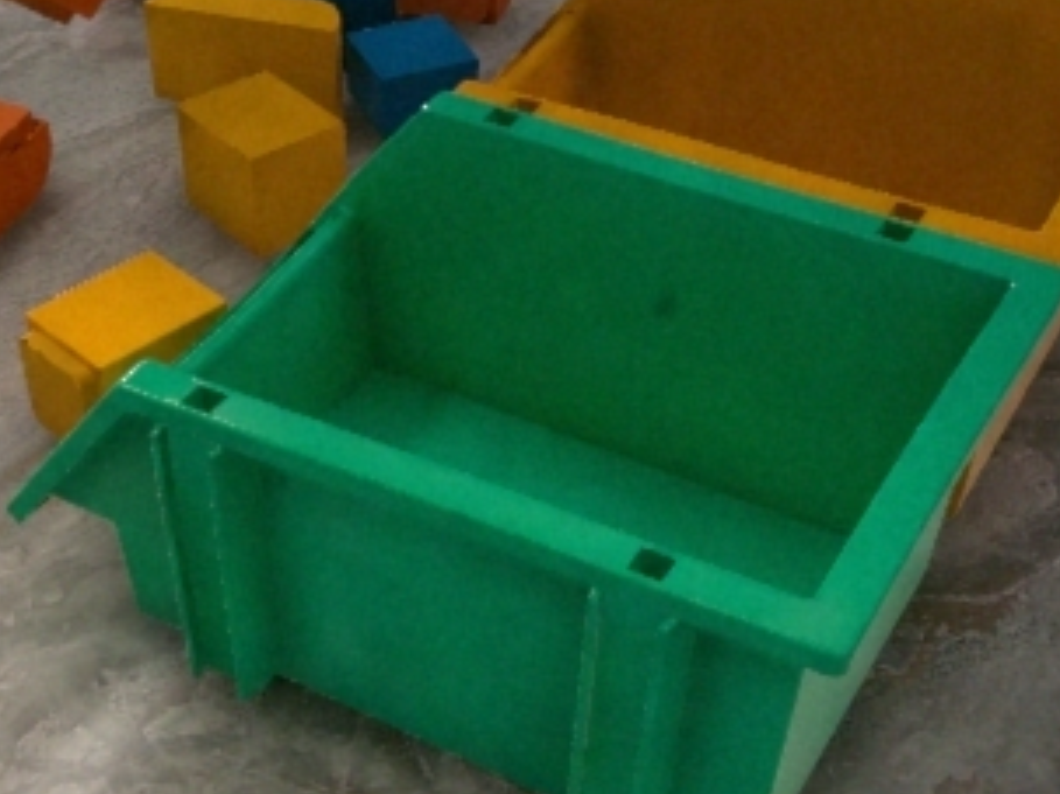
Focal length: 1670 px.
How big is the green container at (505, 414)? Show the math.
Actual size ≈ 13.3 cm
Edges: (387, 723), (655, 151)
Apparent size = √((655 - 387)² + (723 - 151)²) = 632 px
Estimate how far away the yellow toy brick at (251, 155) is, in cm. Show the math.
Actual size ≈ 4.4 cm
Edges: (204, 216), (300, 94)
Apparent size = √((300 - 204)² + (216 - 94)²) = 155 px
Distance = focal length · actual size / apparent size = 1670 · 4.4 / 155 = 47.4 cm
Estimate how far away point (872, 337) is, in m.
0.345
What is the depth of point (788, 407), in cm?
36.8
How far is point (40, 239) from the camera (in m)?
0.486
